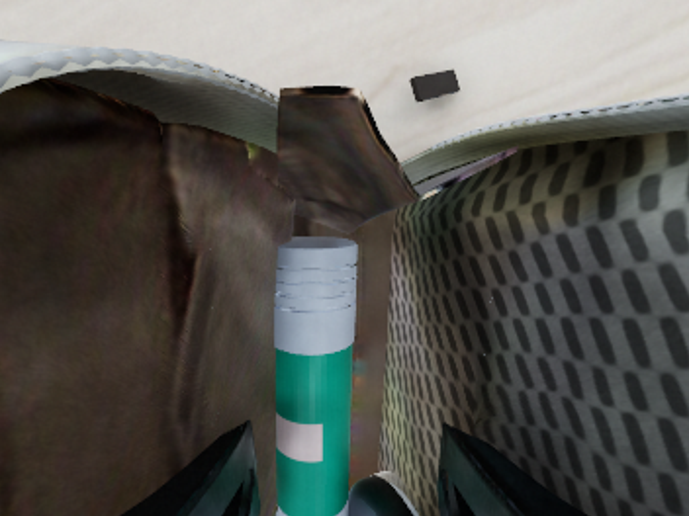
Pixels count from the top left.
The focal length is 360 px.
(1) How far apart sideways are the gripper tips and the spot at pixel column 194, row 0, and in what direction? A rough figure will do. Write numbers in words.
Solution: four centimetres left
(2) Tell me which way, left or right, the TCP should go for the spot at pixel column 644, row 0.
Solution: right
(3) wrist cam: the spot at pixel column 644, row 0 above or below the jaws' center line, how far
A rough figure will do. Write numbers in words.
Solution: eleven centimetres up
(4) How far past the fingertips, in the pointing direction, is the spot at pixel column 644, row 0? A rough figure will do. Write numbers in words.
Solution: five centimetres
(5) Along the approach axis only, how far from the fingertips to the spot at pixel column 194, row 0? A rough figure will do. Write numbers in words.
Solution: five centimetres
